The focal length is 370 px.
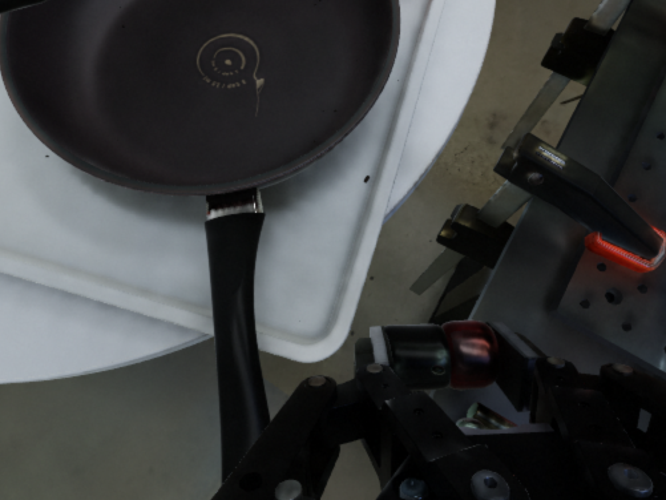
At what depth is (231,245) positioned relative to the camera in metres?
0.250

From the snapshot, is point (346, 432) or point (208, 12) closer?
point (346, 432)

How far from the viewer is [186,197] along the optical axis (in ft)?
1.088

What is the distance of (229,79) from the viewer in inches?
14.16

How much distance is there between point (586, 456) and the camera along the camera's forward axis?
0.066m

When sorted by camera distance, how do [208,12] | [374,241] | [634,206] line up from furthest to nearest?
[208,12], [374,241], [634,206]

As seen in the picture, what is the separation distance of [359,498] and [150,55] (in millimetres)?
986

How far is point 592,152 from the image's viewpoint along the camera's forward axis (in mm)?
235

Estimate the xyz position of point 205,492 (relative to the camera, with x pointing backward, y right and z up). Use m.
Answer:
(-0.909, -0.318, -0.614)

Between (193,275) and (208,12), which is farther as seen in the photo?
(208,12)

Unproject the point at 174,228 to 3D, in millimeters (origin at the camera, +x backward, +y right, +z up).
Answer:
(-324, -132, 17)

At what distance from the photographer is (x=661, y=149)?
0.725 ft

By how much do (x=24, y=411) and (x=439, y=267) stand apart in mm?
1172

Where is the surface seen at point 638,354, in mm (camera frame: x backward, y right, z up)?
(-185, 169, -58)

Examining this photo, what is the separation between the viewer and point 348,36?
366 mm

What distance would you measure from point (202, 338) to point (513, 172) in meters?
0.262

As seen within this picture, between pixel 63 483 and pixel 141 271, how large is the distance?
0.991m

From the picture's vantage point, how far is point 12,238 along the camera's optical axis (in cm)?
32.8

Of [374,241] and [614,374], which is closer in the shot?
[614,374]

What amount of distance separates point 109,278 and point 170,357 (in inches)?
31.54

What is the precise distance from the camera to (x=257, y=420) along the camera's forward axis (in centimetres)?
20.3

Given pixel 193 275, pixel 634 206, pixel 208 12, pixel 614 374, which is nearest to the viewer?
pixel 614 374

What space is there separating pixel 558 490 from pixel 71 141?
372 mm
